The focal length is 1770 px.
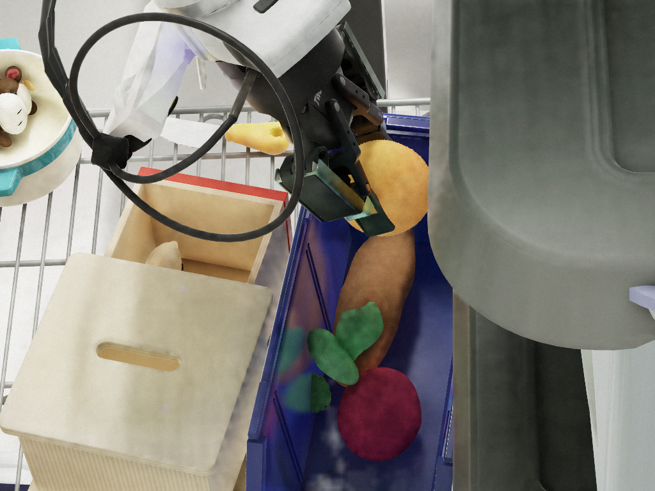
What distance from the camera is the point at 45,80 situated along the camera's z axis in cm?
145.9

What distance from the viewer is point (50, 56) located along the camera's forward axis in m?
1.09

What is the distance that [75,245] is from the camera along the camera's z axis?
2327 mm

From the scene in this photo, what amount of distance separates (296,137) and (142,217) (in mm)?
365

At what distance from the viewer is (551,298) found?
0.65m

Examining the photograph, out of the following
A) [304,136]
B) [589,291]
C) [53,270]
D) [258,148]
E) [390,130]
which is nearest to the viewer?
[589,291]

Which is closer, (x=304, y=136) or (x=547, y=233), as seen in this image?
(x=547, y=233)

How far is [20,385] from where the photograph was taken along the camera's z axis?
1185 mm

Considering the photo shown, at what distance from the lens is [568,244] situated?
0.64 m

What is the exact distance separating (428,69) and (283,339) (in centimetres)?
135.2

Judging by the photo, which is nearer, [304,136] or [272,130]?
[304,136]

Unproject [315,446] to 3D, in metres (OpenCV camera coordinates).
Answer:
(-0.009, 0.144, 1.268)

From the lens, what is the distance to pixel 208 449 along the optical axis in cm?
114.8

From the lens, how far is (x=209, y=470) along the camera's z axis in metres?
1.14

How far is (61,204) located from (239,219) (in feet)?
3.60

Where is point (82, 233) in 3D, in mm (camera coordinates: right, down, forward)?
(-325, -16, 2338)

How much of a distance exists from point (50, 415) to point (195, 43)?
0.903ft

